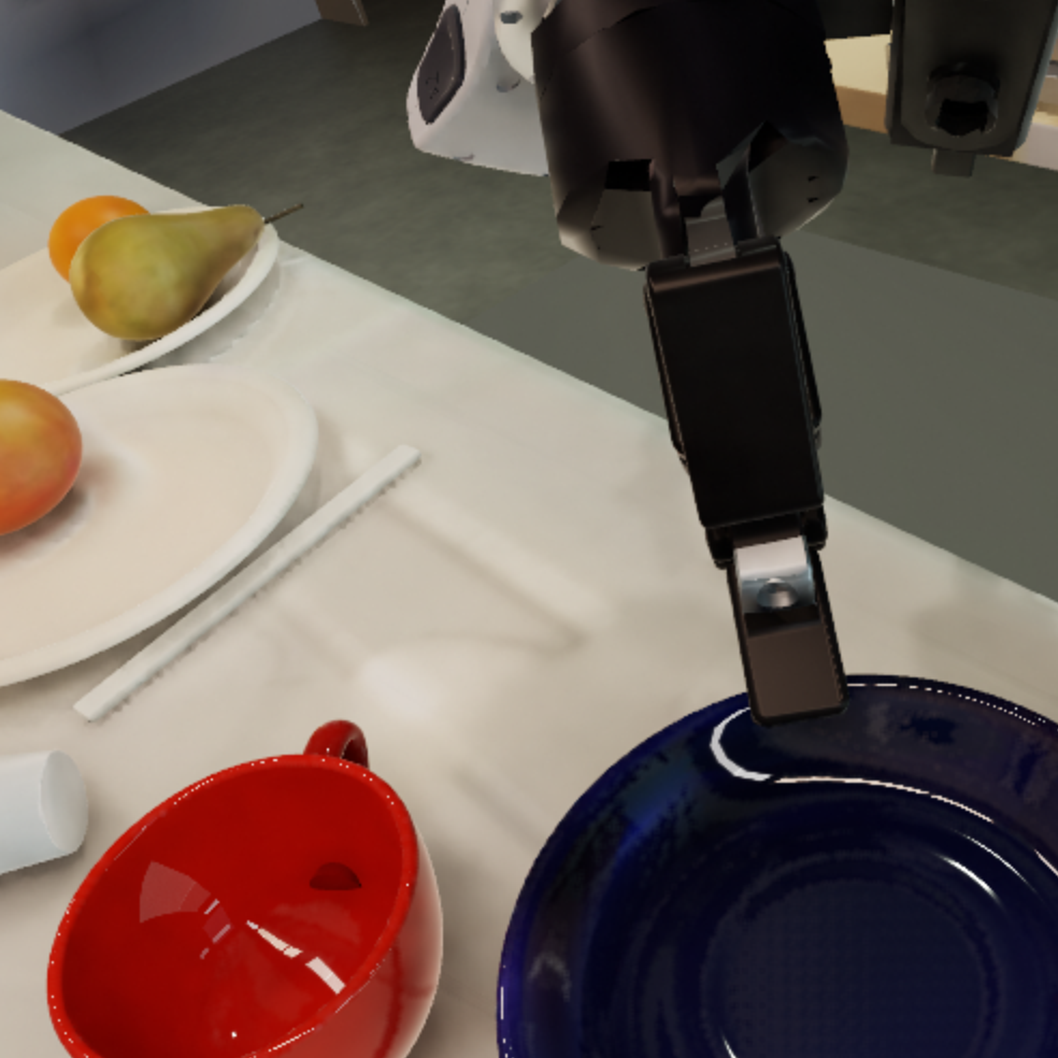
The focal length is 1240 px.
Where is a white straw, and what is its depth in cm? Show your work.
Location: (379, 476)
Edges: (81, 716), (414, 449)
Span in pixels = sqrt((414 - 81)^2 + (716 - 449)^2) = 427 px
Actual span: about 17.4 cm
Depth = focal length * actual span / span in pixels = 1240 * 17.4 / 427 = 50.5 cm
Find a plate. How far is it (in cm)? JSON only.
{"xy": [211, 459], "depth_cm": 58.7}
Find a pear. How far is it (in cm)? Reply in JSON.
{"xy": [155, 295], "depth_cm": 66.8}
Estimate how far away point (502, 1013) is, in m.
0.237
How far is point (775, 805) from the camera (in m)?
0.280
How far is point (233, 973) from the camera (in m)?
0.341
